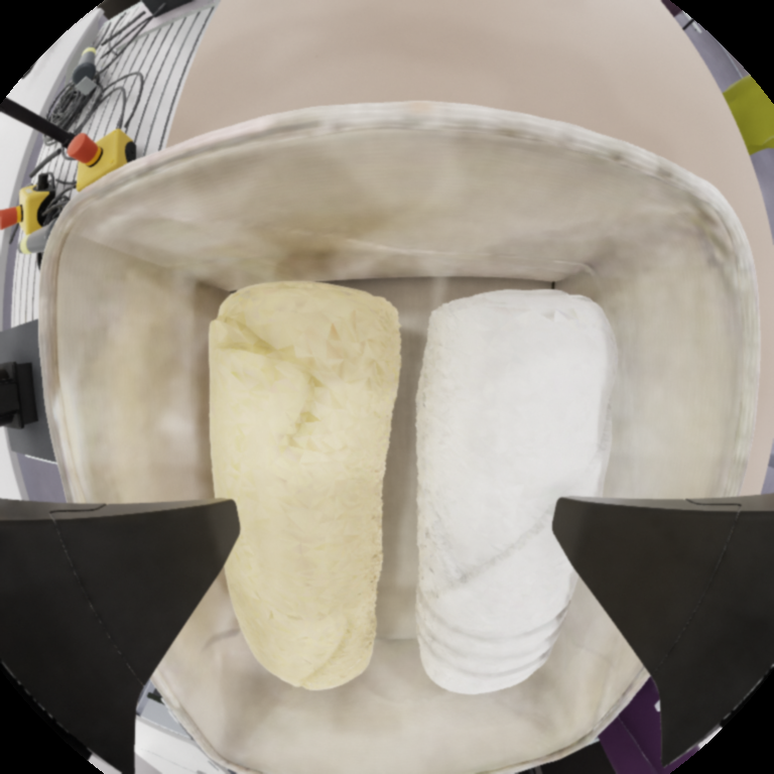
Query: Give me the in-plane correction for aiming the gripper at the yellow rolled towel at (313, 409). Reply in plain English.
Result: To line the gripper up with the yellow rolled towel at (313, 409), it should move 2.6 centimetres to the left and 2.3 centimetres up.
Query: How far do the arm's fingertips sit from the white rolled towel at (503, 384)? Reply in plain English.
Result: From the end effector fingertips to the white rolled towel at (503, 384) it is 5.5 centimetres.
Query: Tell the distance of the fingers tips to the spot at pixel (503, 232). Reply in plain English.
Result: From the fingertips, the distance to the spot at pixel (503, 232) comes to 10.9 centimetres.
Query: Would a 1 centimetre advance of the TCP along its approach vector fall short of the yellow rolled towel at (313, 409)?
Result: yes
Query: Is the spot at pixel (461, 520) left or right of the gripper, and by how much? Reply in plain English.
Result: The lateral offset of the spot at pixel (461, 520) from the gripper fingertips is 2.5 centimetres to the right.
Query: How much do the fingers need to go left or right to get in line with the spot at pixel (655, 217)? Reply in plain English.
Result: With respect to the gripper tips, the lateral displacement of the spot at pixel (655, 217) is 8.9 centimetres to the right.
